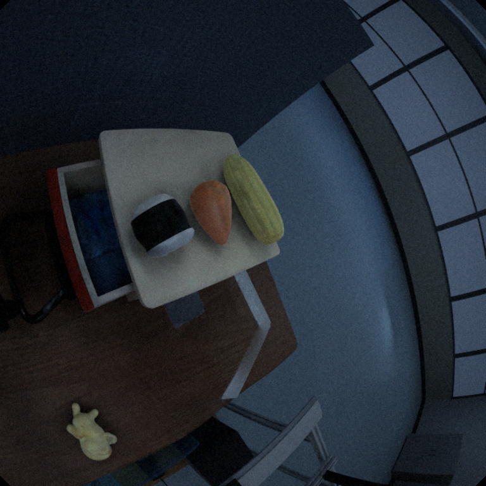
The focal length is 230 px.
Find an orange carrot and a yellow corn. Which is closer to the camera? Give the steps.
Orange carrot: at (207, 196), depth: about 16.7 cm
Yellow corn: at (262, 220), depth: about 19.9 cm
Comparison: 16.7 < 19.9
Closer to the camera: orange carrot
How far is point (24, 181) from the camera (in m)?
0.174
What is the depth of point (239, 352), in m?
0.295
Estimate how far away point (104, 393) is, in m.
0.177
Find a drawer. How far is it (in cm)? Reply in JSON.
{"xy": [91, 182], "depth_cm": 18.1}
